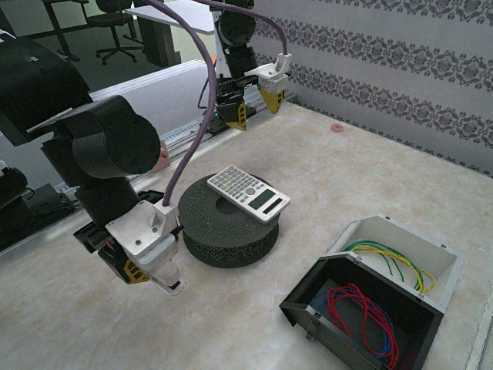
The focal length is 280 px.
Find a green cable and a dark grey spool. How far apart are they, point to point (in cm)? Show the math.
Green cable: pixel (368, 241), depth ≈ 53.4 cm
Dark grey spool: pixel (229, 236), depth ≈ 48.6 cm
Offset across the image ≈ 26.3 cm
Depth offset = 53.4 - 48.6 = 4.8 cm
Total distance = √(offset across the image² + depth offset²) = √(26.3² + 4.8²) = 26.7 cm
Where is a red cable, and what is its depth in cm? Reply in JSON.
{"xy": [380, 317], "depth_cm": 43.1}
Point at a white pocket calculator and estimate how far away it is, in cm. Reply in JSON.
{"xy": [228, 184], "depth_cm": 56.5}
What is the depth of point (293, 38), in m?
0.972
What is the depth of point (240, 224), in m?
0.505
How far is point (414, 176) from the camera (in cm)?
70.4
